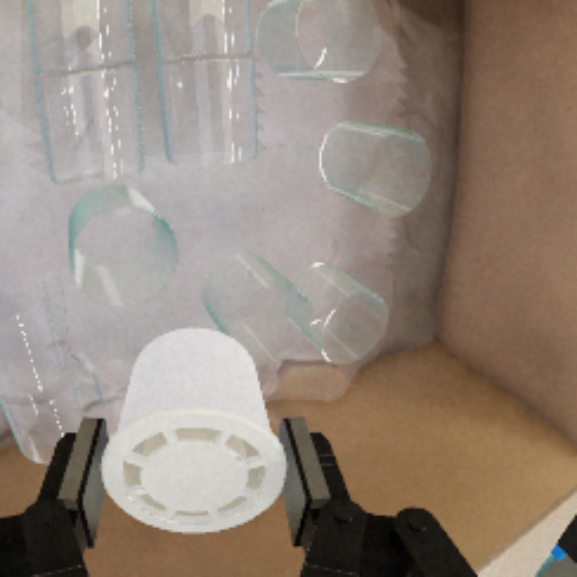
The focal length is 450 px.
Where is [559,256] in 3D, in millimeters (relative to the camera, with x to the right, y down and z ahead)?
(204, -20, 298)

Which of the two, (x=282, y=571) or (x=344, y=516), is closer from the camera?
(x=344, y=516)

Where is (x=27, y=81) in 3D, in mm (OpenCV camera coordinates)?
(-131, -108, 187)

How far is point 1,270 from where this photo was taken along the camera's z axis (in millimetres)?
217

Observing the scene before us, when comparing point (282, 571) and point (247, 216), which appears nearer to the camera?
point (282, 571)

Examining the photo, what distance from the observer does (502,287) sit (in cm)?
35.4

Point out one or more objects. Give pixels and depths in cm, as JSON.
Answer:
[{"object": "white cylindrical component", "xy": [195, 471], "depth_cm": 12.6}, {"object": "clear plastic casing", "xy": [353, 15], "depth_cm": 23.3}]

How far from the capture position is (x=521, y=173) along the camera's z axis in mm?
311

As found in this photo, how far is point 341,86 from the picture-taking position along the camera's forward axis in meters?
0.29

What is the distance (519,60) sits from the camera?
0.28 m

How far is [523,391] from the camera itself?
13.64 inches

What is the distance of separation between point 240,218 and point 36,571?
0.802 feet

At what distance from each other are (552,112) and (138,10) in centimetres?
28.2

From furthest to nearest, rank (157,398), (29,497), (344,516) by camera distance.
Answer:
1. (29,497)
2. (157,398)
3. (344,516)

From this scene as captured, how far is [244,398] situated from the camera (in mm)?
136

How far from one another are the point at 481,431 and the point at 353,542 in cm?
27.1

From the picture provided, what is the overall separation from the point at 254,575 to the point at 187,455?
0.15 m

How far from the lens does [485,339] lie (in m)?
0.38
